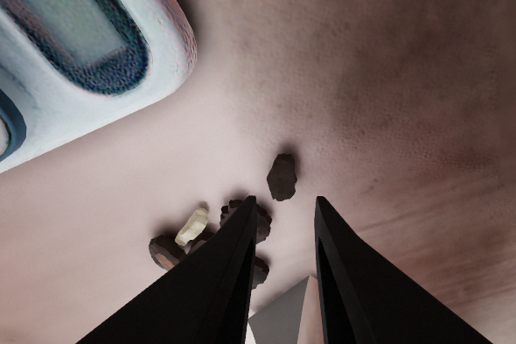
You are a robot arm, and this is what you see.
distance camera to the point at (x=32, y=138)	4.2 inches
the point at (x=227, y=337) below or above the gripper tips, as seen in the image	Below
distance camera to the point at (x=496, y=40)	4.2 inches
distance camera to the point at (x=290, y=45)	4.2 inches
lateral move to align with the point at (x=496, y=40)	Right 3.0 inches
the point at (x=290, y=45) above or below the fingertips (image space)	Above
